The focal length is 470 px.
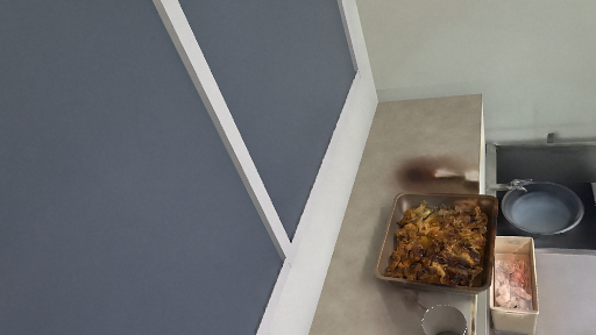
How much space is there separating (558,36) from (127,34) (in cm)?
152.6

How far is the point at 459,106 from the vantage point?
1839 millimetres

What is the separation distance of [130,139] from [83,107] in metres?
0.090

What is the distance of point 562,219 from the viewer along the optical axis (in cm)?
188.8

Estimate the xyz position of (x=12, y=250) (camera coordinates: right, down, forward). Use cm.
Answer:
(-31.2, 9.1, 51.0)

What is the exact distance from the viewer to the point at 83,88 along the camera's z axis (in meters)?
0.601

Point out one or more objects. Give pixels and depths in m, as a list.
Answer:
- cream plastic tray [523, 319]: 1.287 m
- shallow round container [565, 213]: 1.905 m

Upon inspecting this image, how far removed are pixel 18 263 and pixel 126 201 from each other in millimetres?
172

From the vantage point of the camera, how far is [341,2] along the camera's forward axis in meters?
1.532

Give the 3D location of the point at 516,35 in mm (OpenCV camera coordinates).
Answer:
(783, -474, 1672)

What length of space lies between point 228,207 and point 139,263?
0.826 ft

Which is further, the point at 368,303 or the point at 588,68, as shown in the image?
the point at 588,68

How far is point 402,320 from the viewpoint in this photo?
1221 mm

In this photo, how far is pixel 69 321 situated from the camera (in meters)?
0.573

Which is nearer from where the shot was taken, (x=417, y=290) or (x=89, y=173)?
(x=89, y=173)

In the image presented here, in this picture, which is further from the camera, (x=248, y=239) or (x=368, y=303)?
(x=368, y=303)

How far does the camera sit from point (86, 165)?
0.603 meters

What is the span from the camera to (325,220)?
4.628 feet
